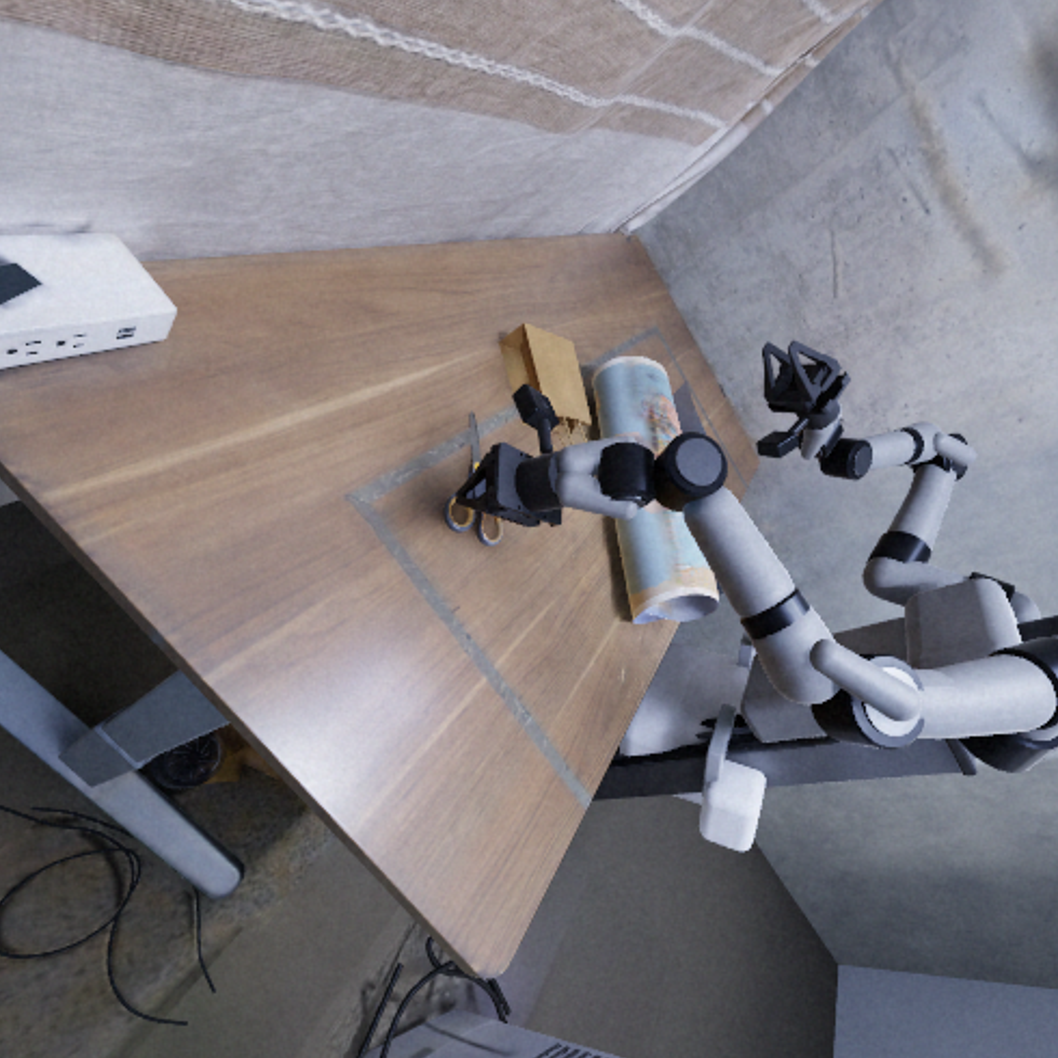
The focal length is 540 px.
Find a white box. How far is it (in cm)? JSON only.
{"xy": [78, 283], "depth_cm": 40.7}
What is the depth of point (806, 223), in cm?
131.4
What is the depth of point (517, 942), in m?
0.552
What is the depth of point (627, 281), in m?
1.318
